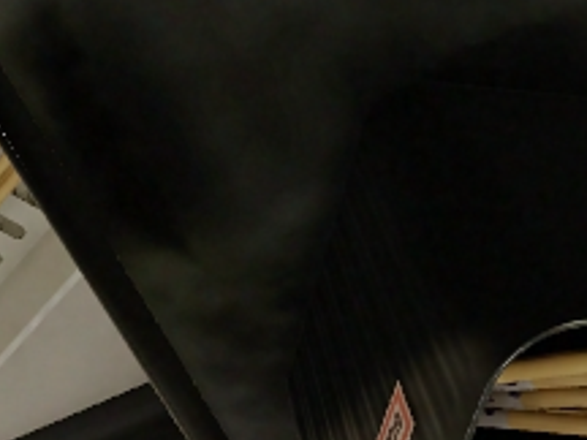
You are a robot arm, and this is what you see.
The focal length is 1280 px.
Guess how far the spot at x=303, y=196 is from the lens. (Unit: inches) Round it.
16 inches
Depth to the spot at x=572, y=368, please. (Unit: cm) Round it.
32 centimetres
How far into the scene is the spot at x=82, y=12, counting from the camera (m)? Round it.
0.35 metres
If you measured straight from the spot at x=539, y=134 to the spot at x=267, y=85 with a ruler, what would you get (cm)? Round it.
8 centimetres
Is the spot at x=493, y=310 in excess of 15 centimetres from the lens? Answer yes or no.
Yes
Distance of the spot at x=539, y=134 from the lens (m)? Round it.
0.36 metres
